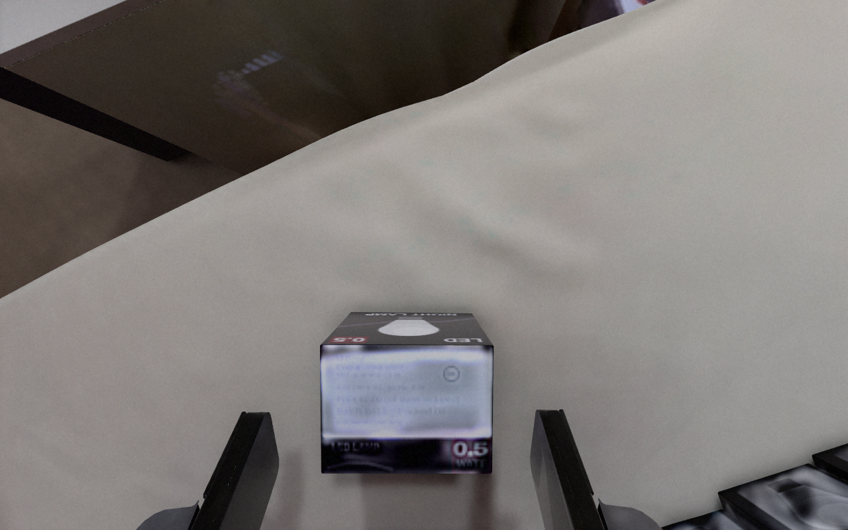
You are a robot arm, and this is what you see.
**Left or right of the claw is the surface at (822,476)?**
right

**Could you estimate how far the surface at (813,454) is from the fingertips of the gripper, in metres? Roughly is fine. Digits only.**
0.17

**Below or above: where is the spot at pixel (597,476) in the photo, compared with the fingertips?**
Below.

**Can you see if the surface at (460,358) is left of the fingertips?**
Nope.

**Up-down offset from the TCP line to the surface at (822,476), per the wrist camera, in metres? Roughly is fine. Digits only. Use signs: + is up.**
-0.05

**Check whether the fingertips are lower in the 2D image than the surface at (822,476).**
Nope.

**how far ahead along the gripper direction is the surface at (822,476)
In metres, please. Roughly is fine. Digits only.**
0.02

